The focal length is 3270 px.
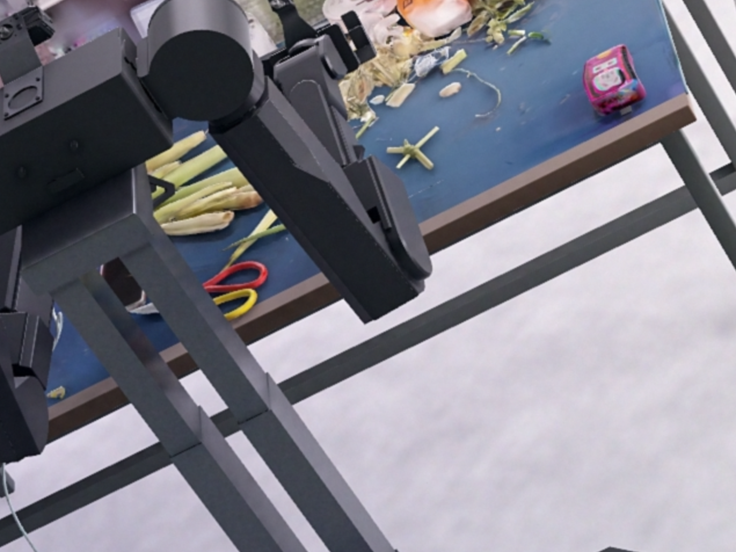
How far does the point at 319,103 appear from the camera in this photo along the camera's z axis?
404.0 cm

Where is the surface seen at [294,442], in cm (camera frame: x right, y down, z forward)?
(-8.7, 19.8, 389.8)

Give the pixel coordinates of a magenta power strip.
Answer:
[618,85]

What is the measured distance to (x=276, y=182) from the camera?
380.9 cm

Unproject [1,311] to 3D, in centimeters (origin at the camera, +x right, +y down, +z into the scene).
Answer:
(-46.3, 4.5, 412.9)

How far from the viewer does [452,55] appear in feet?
14.706

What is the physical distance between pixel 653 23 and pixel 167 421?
2.938ft

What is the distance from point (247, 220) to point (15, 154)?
72.7cm

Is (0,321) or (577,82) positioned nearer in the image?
(0,321)

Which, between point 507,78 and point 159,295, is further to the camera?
point 507,78

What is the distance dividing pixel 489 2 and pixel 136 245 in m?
0.954

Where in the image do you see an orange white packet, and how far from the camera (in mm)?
(423,0), 4517 mm

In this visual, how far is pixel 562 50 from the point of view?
4.350 m

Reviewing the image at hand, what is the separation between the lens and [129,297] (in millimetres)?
4413

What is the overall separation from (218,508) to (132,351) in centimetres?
25.4

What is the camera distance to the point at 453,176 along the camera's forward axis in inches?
167.50

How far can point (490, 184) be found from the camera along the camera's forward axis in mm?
4197

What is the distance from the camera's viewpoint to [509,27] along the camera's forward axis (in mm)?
4462

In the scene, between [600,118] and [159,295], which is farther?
[600,118]
